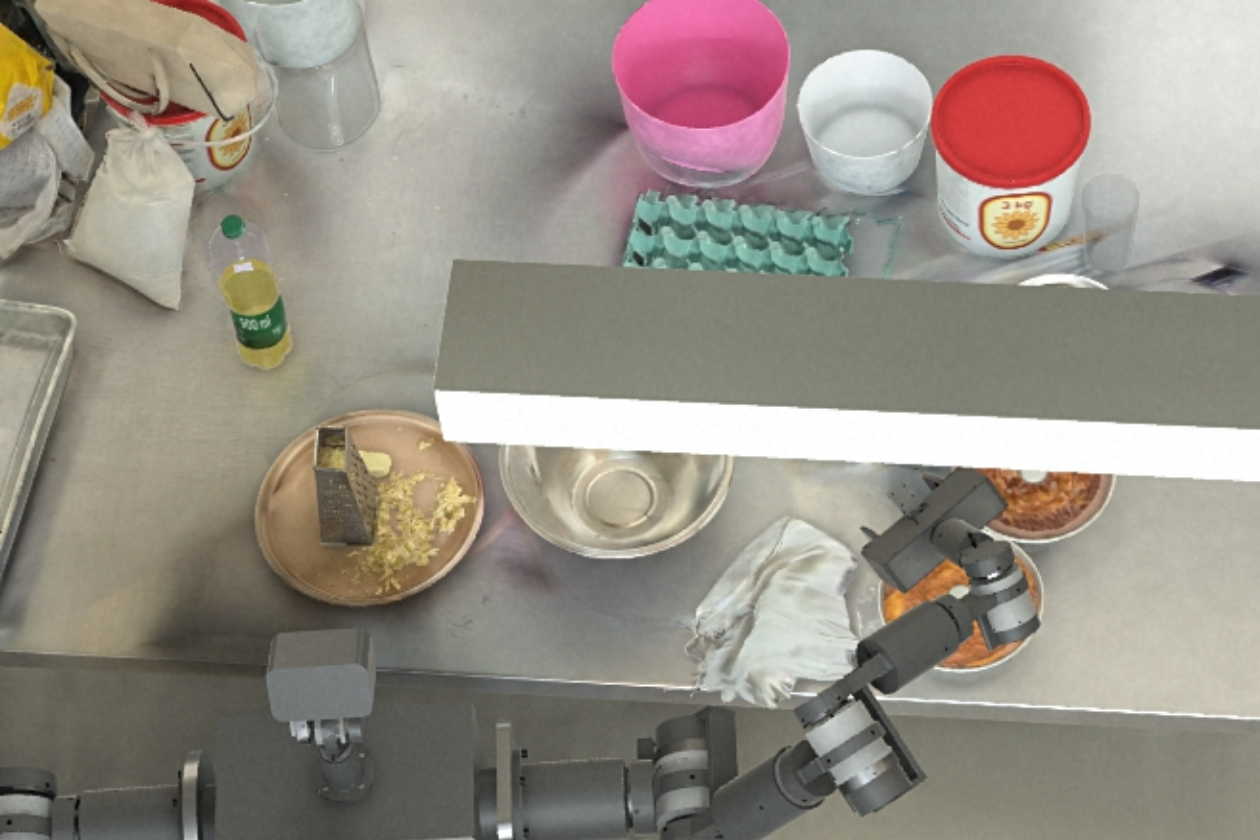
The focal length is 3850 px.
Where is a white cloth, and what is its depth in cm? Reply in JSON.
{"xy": [793, 608], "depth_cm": 459.3}
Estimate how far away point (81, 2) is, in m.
4.744
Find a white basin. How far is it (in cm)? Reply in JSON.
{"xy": [881, 108], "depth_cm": 498.8}
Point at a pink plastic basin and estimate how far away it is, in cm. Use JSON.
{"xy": [695, 135], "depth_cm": 480.1}
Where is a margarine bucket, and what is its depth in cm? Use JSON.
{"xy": [1011, 171], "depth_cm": 472.0}
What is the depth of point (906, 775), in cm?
407.4
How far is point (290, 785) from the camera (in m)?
4.246
